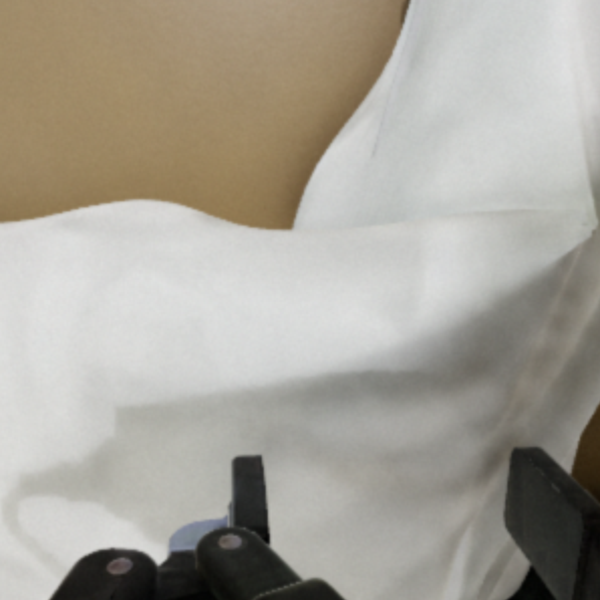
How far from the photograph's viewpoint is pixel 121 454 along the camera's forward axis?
19.6cm

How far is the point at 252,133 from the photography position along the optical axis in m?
0.231

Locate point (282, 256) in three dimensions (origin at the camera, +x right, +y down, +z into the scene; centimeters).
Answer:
(-0.3, -0.8, 13.8)

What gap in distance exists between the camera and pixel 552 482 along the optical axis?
5.59 inches

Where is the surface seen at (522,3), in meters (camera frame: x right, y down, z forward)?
(0.039, -0.050, 0.135)

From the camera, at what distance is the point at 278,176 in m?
0.234

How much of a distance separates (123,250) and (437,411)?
0.079 metres

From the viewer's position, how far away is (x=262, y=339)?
14.2 cm

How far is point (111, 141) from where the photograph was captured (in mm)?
232

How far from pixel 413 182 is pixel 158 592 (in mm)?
96

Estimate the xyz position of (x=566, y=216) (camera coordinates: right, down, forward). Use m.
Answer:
(0.042, -0.012, 0.115)

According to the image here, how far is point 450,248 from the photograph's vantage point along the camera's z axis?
0.122 meters

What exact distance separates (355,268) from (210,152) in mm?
117

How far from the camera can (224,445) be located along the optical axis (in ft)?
0.576

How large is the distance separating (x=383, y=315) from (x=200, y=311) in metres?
0.044

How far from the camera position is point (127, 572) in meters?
0.105

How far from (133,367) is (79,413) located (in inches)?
1.26

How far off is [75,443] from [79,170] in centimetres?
9.0

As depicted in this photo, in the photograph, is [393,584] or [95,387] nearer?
[95,387]
